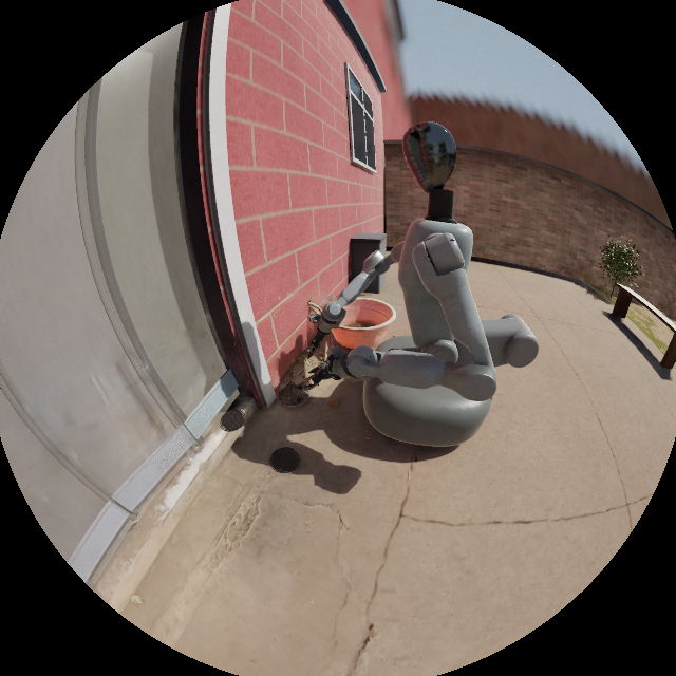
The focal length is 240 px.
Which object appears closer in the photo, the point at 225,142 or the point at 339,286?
the point at 225,142

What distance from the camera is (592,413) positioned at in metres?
0.815

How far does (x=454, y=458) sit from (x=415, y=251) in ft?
2.668

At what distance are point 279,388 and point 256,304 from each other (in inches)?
18.74

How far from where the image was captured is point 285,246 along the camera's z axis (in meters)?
1.140

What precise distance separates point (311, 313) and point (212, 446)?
99.3 centimetres

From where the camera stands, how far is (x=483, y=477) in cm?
73.0

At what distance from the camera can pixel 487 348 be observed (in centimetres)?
55.4

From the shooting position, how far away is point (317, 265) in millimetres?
1530

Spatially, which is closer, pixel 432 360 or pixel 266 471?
pixel 432 360

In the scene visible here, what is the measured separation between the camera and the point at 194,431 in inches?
29.89

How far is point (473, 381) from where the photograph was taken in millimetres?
541

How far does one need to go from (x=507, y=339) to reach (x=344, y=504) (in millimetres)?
833

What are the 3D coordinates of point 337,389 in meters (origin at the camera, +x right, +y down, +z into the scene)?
(-0.003, 0.263, 1.227)

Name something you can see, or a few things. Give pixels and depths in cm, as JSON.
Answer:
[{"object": "black disc", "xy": [283, 454], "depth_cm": 88.9}]

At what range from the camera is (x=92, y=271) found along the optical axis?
1.237 feet

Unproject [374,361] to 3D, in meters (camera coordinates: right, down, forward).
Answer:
(0.108, 0.070, 0.708)

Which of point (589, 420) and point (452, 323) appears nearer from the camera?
point (452, 323)
